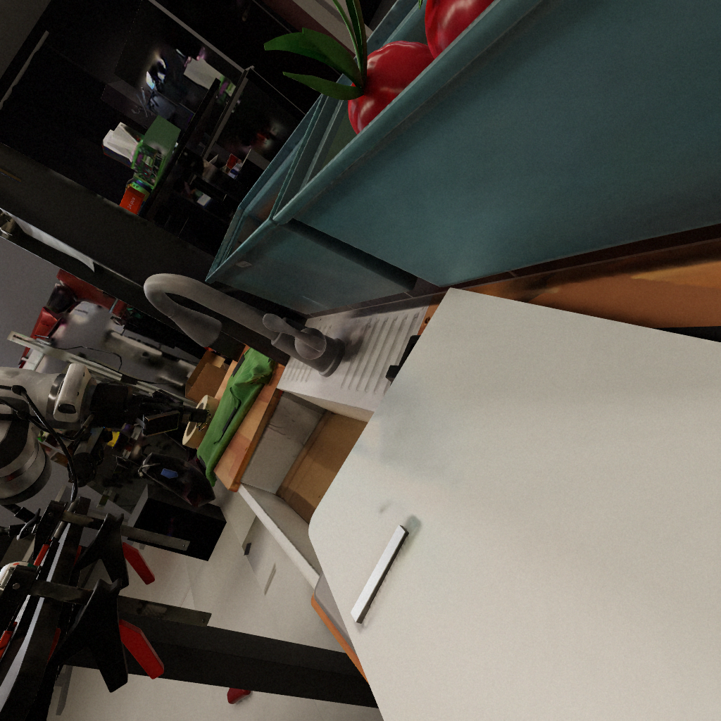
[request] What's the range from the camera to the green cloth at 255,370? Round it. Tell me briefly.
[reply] Depth: 0.71 m.
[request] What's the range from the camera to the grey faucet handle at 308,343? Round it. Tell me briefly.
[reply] Depth: 0.46 m.
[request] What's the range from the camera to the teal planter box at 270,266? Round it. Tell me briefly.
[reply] Depth: 0.39 m.
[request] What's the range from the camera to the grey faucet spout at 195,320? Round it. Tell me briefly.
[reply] Depth: 0.53 m.
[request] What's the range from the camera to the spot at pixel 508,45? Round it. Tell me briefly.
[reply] Depth: 0.12 m.
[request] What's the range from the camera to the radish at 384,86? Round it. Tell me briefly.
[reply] Depth: 0.18 m.
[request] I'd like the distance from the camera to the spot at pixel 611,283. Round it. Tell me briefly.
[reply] Close to 0.25 m.
